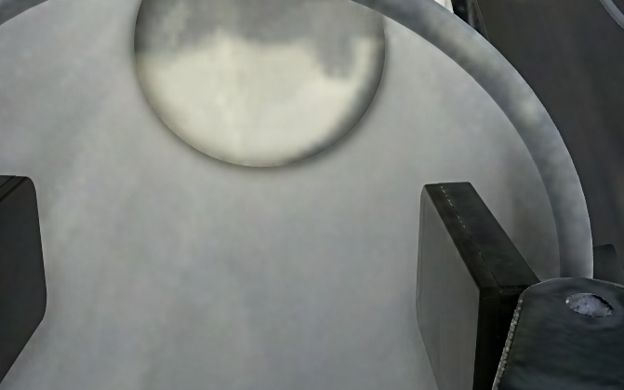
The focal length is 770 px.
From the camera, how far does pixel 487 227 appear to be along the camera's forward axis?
0.090 m

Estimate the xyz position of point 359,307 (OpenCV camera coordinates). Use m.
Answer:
(0.009, 0.021, 0.144)

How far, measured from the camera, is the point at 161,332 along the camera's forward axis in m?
0.142

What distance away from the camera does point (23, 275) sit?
0.103 m

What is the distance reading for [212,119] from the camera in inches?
7.49

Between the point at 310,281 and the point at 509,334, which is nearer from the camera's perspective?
the point at 509,334

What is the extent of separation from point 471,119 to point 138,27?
0.315 ft

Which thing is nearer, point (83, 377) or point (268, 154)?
point (83, 377)

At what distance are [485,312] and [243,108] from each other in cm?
12.2

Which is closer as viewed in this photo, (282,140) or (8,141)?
(8,141)

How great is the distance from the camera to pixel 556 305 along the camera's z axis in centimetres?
6.6

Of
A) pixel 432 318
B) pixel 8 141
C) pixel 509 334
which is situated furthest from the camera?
pixel 8 141

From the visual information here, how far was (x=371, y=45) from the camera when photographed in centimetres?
18.2

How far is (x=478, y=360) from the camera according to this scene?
7.7 centimetres

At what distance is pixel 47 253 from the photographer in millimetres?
132

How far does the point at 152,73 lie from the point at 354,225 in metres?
0.064

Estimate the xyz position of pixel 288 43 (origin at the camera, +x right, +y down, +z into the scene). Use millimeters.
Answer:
(-5, -36, 181)

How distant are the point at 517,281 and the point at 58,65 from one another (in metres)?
0.092

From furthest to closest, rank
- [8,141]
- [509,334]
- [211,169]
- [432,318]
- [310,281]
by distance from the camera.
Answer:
[211,169], [310,281], [8,141], [432,318], [509,334]

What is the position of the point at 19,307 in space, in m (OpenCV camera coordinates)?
(-0.039, 0.015, 0.101)

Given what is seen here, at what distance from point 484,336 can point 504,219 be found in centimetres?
3.7

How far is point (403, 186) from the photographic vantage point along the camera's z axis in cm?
15.6
